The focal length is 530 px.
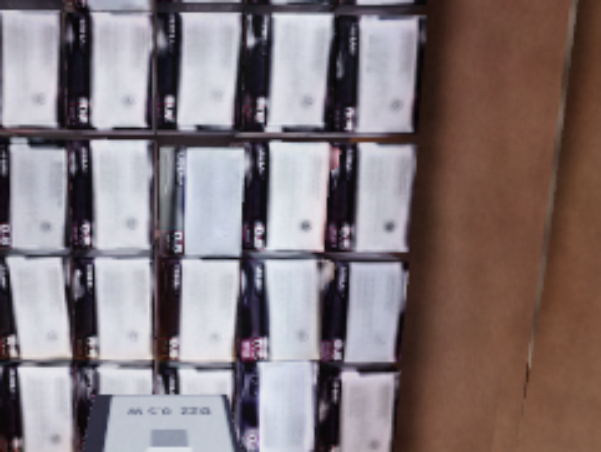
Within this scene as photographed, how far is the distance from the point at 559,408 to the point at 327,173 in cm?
12.1

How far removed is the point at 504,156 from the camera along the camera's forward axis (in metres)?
0.210

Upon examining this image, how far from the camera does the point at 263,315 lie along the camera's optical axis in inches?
9.84

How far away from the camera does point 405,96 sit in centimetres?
25.2

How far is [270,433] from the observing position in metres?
0.259

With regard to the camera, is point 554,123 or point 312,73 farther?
point 312,73

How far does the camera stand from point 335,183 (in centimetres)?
25.0

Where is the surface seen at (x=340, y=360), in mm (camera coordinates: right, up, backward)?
(16, -65, -263)

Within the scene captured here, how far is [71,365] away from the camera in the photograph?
0.232m

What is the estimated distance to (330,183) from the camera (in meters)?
0.250

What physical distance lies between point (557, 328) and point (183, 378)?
149 millimetres

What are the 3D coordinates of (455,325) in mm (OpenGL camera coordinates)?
(60, -42, -242)

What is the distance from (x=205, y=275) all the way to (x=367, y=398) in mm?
100

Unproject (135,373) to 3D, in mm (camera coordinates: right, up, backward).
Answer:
(-79, -71, -238)

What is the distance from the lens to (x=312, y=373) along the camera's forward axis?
0.854ft

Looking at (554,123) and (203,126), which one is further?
(203,126)

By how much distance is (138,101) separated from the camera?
0.222 m

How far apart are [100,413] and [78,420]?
0.128 meters

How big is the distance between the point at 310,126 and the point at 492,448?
143mm

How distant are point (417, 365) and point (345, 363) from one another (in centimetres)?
3.3
